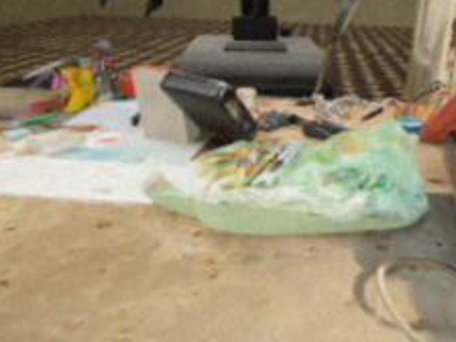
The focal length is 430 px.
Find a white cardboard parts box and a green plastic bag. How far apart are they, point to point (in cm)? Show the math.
White cardboard parts box: at (161, 117), depth ≈ 76.1 cm
Green plastic bag: at (326, 198), depth ≈ 54.8 cm
Gap in the image plane ≈ 29.9 cm
Depth gap = 76.1 - 54.8 = 21.3 cm
Distance = sqrt(gap in the image plane^2 + depth gap^2) = sqrt(29.9^2 + 21.3^2) = 36.7 cm
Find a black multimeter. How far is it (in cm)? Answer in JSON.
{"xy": [233, 115], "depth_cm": 67.0}
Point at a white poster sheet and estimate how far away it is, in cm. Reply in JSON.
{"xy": [74, 176], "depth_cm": 63.4}
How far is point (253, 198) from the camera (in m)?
0.493
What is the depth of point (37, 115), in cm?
89.7
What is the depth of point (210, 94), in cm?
62.3
